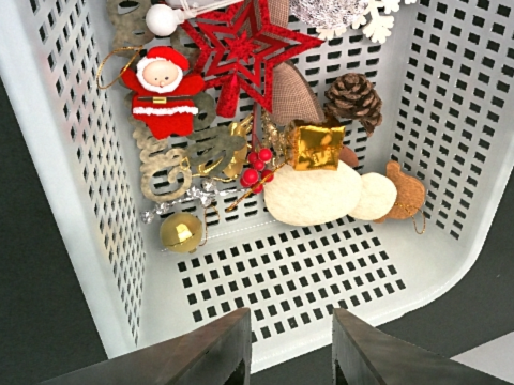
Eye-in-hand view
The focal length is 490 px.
which direction should the robot hand go, and how much, to face the red star ornament located at (242,49) straight on
In centimeters, please. Just the number. Use signs: + is right and down.
=> (-3.3, -7.0)
distance gripper fingertips→the gold gift box ornament located at (304,137)? In centimeters, please. Just the number.
=> 21.0
From what the wrist cam shows, up or down to be dead-on the red santa ornament located at (154,94)?
=> up
How far do I need to slide sideways to line up with the grey-gold lettering ornament located at (150,170)? In centimeters, please. Just the number. Positive means right.
=> -9.9
fingertips to the light grey plastic basket located at (19,64) under 24 cm?
=> Yes.
How big is the sideways gap from the hand to the red santa ornament located at (154,94), and which way? In centimeters, please. Just the number. Positive means right.
=> -8.3
Are my finger tips less than 10 cm off from the spot at (270,145)?
=> No.
I'm teleoperating. How do I nudge the gripper in its own frame to get to the spot at (53,70)? In centimeters, please. Just the number. Positive means right and down and forward.
=> (-9.1, -6.3, +7.6)
